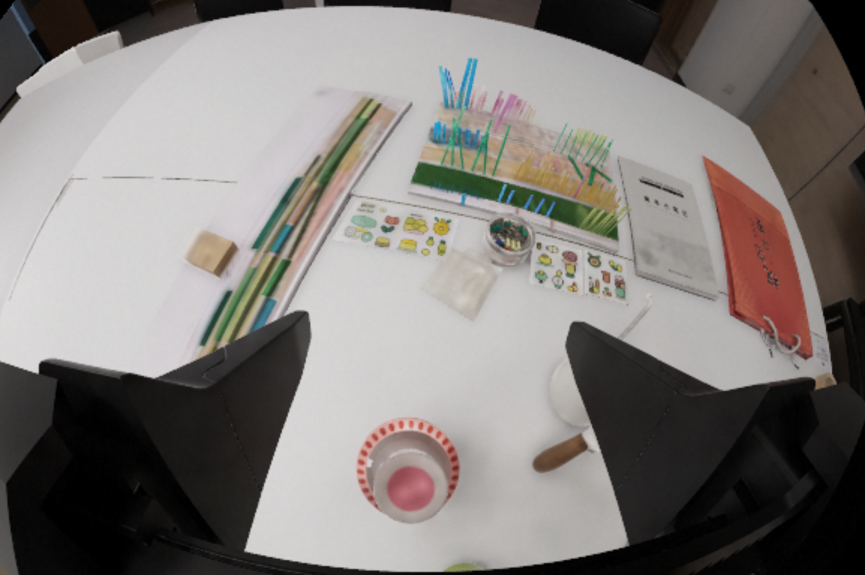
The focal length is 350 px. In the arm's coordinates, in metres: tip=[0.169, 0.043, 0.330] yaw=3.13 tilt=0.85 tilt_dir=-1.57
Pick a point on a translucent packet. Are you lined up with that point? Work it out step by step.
Translucent packet: at (468, 274)
Where the gripper would land, going straight down: (417, 408)
Error right in the picture ≈ 0.055 m
Error up in the picture ≈ 0.155 m
Picture right, in the arm's axes = (cos(yaw), sin(yaw)) = (cos(3.13), sin(3.13)) = (-1.000, 0.012)
Picture up, in the arm's axes = (-sin(yaw), cos(yaw)) = (-0.012, -1.000)
Move = error right × picture right + error up × picture up = 0.055 × (-1.000, 0.012) + 0.155 × (-0.012, -1.000) = (-0.057, -0.154) m
Goal = tip + move = (0.169, 0.043) + (-0.057, -0.154) = (0.112, -0.111) m
Length of the move = √((-0.057)² + (-0.154)²) = 0.164 m
Lined up (within 0.02 m)? 0.164 ≥ 0.02, so no
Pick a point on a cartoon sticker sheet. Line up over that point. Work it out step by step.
Cartoon sticker sheet: at (423, 232)
Where the gripper would land, going straight down: (417, 408)
Error right in the picture ≈ 0.002 m
Error up in the picture ≈ 0.213 m
Picture right, in the arm's axes = (cos(yaw), sin(yaw)) = (cos(3.13), sin(3.13)) = (-1.000, 0.012)
Picture up, in the arm's axes = (-sin(yaw), cos(yaw)) = (-0.012, -1.000)
Move = error right × picture right + error up × picture up = 0.002 × (-1.000, 0.012) + 0.213 × (-0.012, -1.000) = (-0.005, -0.213) m
Goal = tip + move = (0.169, 0.043) + (-0.005, -0.213) = (0.164, -0.170) m
Length of the move = √((-0.005)² + (-0.213)²) = 0.213 m
Lined up before moving (within 0.02 m)? 0.213 ≥ 0.02, so no
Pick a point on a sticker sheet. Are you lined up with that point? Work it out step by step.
Sticker sheet: at (606, 271)
Where the gripper would land, going straight down: (417, 408)
Error right in the picture ≈ 0.248 m
Error up in the picture ≈ 0.176 m
Picture right, in the arm's axes = (cos(yaw), sin(yaw)) = (cos(3.13), sin(3.13)) = (-1.000, 0.012)
Picture up, in the arm's axes = (-sin(yaw), cos(yaw)) = (-0.012, -1.000)
Move = error right × picture right + error up × picture up = 0.248 × (-1.000, 0.012) + 0.176 × (-0.012, -1.000) = (-0.250, -0.173) m
Goal = tip + move = (0.169, 0.043) + (-0.250, -0.173) = (-0.081, -0.130) m
Length of the move = √((-0.250)² + (-0.173)²) = 0.304 m
Lined up (within 0.02 m)? 0.304 ≥ 0.02, so no
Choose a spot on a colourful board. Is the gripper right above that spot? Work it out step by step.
Colourful board: at (498, 172)
Where the gripper would land, going straight down: (417, 408)
Error right in the picture ≈ 0.106 m
Error up in the picture ≈ 0.322 m
Picture right, in the arm's axes = (cos(yaw), sin(yaw)) = (cos(3.13), sin(3.13)) = (-1.000, 0.012)
Picture up, in the arm's axes = (-sin(yaw), cos(yaw)) = (-0.012, -1.000)
Move = error right × picture right + error up × picture up = 0.106 × (-1.000, 0.012) + 0.322 × (-0.012, -1.000) = (-0.110, -0.321) m
Goal = tip + move = (0.169, 0.043) + (-0.110, -0.321) = (0.059, -0.278) m
Length of the move = √((-0.110)² + (-0.321)²) = 0.339 m
Lined up (within 0.02 m)? 0.339 ≥ 0.02, so no
